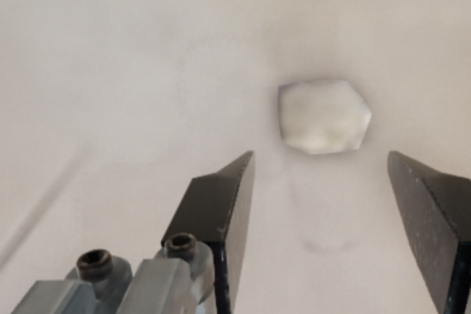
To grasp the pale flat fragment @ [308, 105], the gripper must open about 3.7 centimeters.
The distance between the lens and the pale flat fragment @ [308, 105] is 15.9 centimeters.
